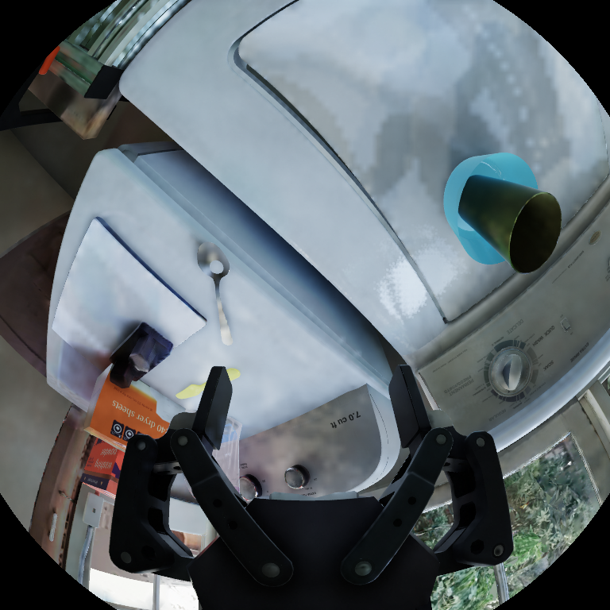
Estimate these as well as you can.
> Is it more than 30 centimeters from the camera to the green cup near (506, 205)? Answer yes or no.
no
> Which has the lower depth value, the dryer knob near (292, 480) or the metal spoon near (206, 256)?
metal spoon
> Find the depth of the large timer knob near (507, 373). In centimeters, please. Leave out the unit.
25.2
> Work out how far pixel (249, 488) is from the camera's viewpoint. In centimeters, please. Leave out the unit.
44.9
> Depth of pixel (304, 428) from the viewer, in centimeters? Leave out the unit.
43.9
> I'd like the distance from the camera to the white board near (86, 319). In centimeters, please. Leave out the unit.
28.3
